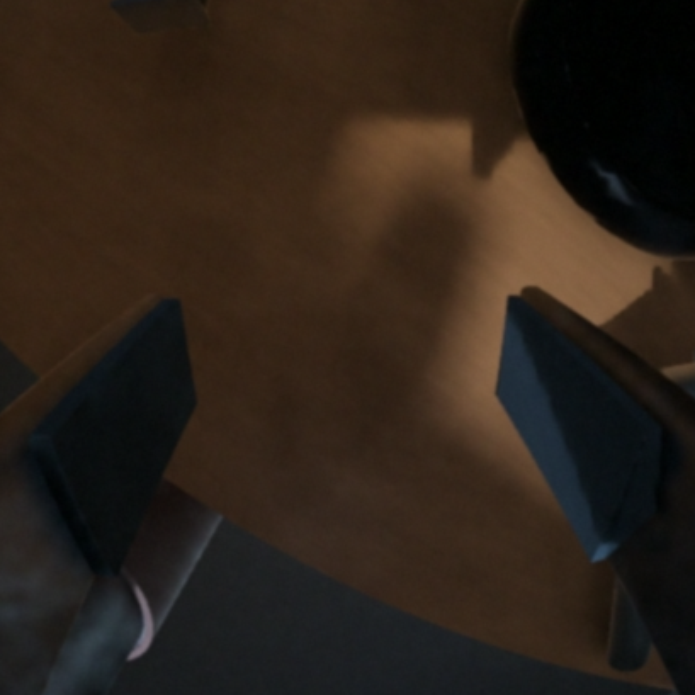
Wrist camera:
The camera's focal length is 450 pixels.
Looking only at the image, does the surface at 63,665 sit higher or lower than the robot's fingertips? Lower
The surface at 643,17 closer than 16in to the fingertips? Yes
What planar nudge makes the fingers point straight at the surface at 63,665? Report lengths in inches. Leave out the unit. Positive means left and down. (+6.8, +9.2)
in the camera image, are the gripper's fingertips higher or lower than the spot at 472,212 Lower
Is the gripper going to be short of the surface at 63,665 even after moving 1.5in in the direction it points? No
